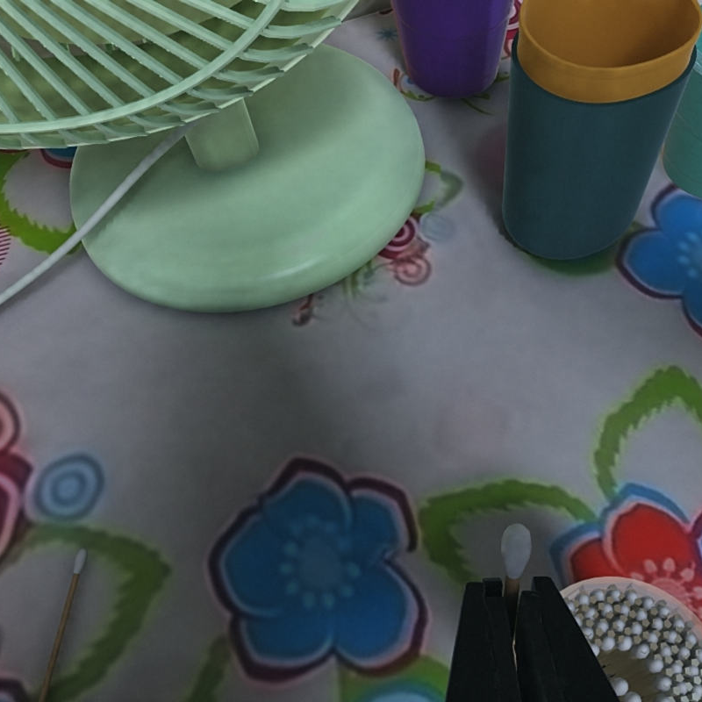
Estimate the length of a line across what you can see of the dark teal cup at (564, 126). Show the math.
Physical size ≈ 6.3 cm
Opposite edges: (507, 123), (667, 132)
Size in pixels = √((667 − 507)² + (132 − 123)²) = 160 px
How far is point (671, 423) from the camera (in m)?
0.279
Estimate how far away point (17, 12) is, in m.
0.142
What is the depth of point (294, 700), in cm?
23.0
